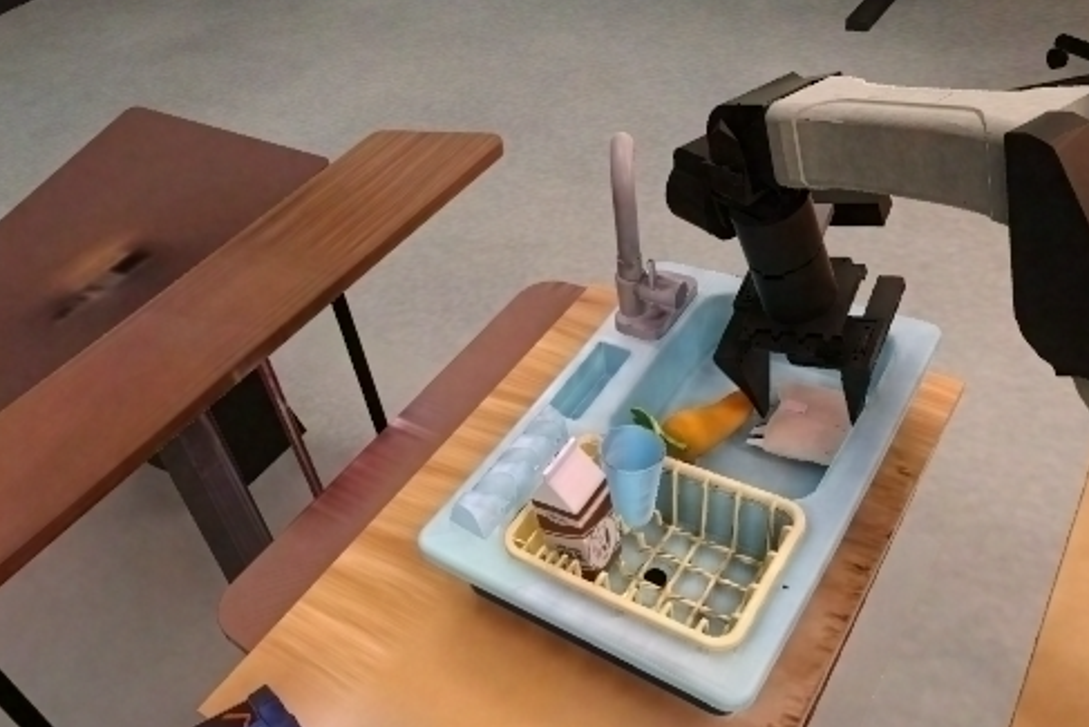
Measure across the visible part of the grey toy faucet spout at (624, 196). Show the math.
Actual span ≈ 12.3 cm
Opposite edges: (620, 132), (631, 279)
Apparent span = √((631 − 620)² + (279 − 132)²) = 147 px
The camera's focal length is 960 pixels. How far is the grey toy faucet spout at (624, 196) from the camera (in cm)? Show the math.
Distance from the camera = focal length × actual span ÷ apparent span = 960 × 12.3 ÷ 147 = 80.3 cm
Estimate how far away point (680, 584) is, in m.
0.712
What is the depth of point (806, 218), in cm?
66.8
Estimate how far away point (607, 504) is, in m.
0.670
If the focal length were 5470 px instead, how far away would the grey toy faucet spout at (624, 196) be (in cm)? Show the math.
Distance from the camera = focal length × actual span ÷ apparent span = 5470 × 12.3 ÷ 147 = 457.7 cm
